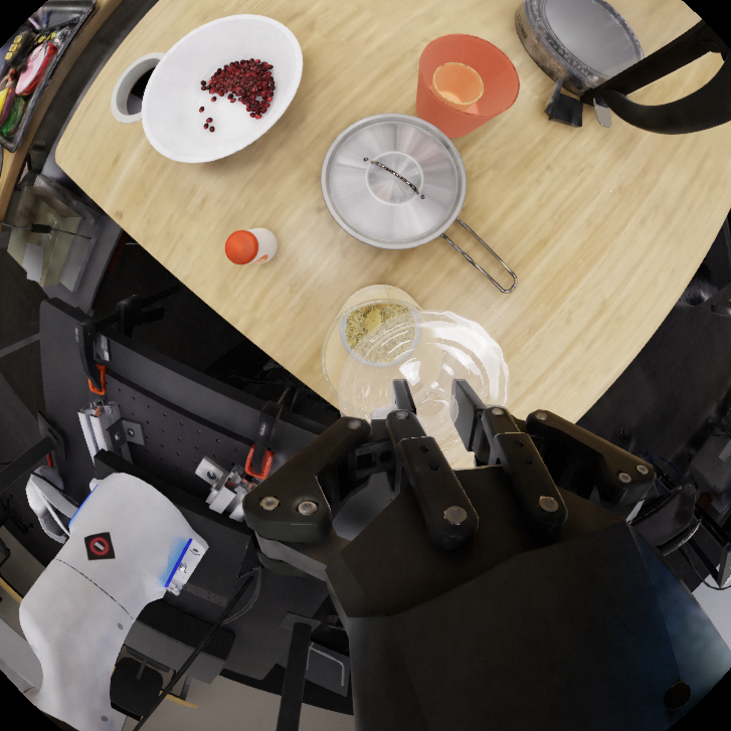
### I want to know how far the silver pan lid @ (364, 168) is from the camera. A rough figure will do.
about 23 cm

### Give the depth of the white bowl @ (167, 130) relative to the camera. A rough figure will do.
about 21 cm

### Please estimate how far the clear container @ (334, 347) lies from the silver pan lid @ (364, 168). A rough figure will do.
about 15 cm

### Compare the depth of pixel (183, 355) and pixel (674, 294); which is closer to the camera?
pixel (674, 294)

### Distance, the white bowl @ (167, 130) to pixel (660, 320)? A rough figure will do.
about 59 cm

